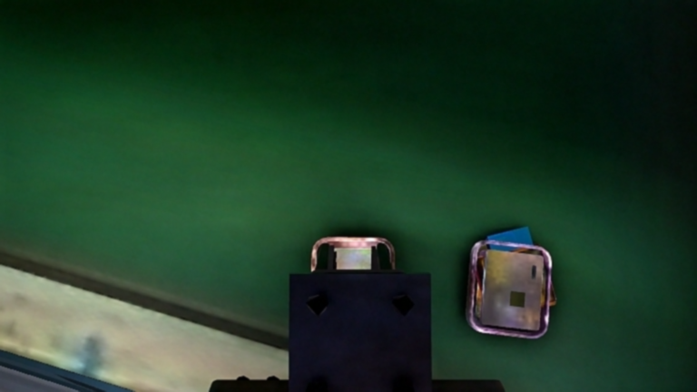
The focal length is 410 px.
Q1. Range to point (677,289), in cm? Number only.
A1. 21.2

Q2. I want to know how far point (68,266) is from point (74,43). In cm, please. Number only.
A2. 12.5

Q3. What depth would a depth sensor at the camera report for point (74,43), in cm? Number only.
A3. 23.0

